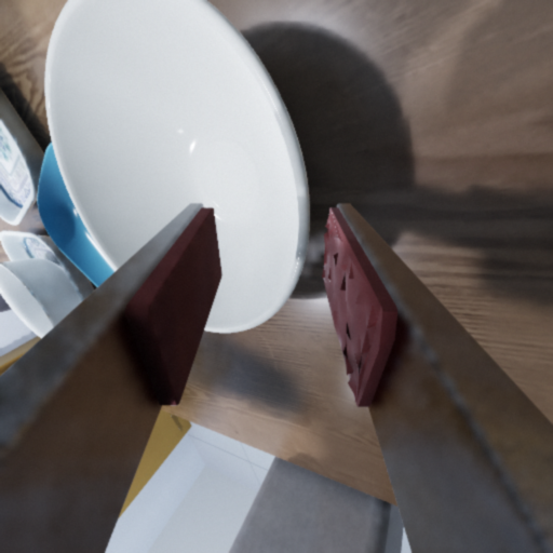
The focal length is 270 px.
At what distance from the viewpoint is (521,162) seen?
0.105 metres

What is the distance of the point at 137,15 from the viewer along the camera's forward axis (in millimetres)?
96

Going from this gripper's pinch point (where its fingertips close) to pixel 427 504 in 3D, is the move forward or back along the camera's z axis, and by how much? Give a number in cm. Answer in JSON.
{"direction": "back", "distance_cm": 4.8}

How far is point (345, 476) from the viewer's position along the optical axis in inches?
10.69

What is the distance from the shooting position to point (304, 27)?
0.117 meters

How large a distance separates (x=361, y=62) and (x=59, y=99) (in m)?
0.136

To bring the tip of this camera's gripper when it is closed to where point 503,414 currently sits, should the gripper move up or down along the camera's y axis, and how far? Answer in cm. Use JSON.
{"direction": "down", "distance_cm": 2.0}

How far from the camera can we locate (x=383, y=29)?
105 millimetres

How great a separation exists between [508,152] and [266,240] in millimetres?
111

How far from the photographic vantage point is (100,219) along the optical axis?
0.535ft

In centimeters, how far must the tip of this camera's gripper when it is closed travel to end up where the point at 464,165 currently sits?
9.6

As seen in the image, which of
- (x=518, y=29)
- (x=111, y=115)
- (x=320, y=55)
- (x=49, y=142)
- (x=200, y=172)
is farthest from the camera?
(x=49, y=142)

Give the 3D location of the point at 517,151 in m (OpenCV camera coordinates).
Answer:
(0.092, -0.048, 0.104)

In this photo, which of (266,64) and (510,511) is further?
(266,64)

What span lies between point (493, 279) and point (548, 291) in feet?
0.067

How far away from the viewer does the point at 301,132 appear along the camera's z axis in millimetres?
137

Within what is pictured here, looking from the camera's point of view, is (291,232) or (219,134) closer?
(291,232)

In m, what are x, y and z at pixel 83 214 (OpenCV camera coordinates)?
(-0.112, -0.036, 0.158)

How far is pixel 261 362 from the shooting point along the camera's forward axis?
0.810 feet

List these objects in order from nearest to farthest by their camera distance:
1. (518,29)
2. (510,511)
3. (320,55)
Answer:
(510,511), (518,29), (320,55)

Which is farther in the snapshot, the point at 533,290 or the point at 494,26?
the point at 533,290

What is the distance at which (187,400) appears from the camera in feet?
1.212

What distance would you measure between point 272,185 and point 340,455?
0.831ft

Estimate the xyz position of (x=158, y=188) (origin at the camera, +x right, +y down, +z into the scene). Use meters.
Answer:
(-0.075, -0.056, 0.172)

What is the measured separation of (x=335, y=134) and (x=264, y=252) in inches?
2.70

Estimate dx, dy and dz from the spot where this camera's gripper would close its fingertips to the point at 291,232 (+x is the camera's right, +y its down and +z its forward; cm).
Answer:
(0.8, -1.0, 4.5)

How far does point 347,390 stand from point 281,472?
7.51 inches
